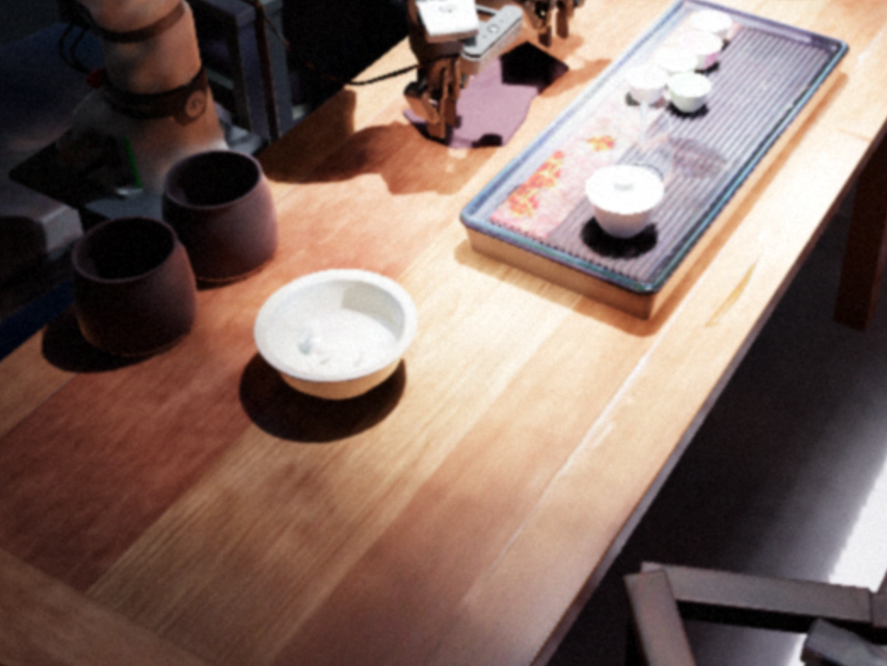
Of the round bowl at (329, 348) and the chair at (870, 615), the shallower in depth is the chair.
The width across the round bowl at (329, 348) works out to 0.5ft.
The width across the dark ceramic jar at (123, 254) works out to 0.4ft.
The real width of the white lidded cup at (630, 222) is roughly 0.3ft.
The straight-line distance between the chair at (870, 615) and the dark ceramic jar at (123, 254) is 2.9ft.
